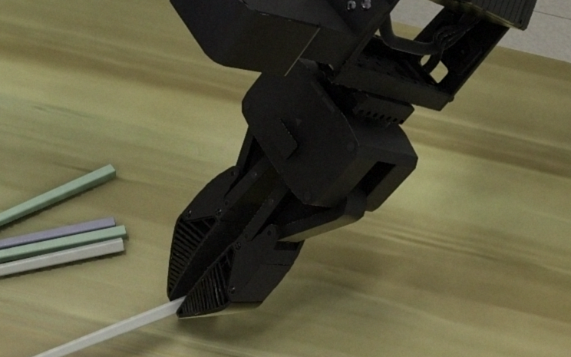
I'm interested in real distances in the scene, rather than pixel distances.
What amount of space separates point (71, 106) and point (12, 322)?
185 millimetres

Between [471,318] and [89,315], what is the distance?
248 millimetres

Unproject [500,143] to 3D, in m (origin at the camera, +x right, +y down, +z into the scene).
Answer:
(0.170, -0.028, 0.671)

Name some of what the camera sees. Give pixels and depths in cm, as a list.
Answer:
- green chopstick (36,251): 54.9 cm

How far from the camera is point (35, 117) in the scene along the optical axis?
24.78 inches

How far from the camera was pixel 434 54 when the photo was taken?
45.2cm

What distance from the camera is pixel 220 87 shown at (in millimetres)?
672

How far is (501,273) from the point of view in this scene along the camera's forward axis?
0.591 metres

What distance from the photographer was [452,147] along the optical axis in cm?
66.2

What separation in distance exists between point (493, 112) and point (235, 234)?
288mm

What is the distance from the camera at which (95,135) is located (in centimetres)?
62.5

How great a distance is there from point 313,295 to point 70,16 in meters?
0.320

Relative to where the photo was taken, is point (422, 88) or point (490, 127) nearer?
point (422, 88)

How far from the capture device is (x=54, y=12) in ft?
2.307

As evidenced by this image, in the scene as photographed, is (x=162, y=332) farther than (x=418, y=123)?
No

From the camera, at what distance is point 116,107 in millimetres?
645

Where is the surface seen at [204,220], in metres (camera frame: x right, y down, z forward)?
(-0.047, 0.024, 0.492)

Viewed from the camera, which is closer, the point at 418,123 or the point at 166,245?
the point at 166,245
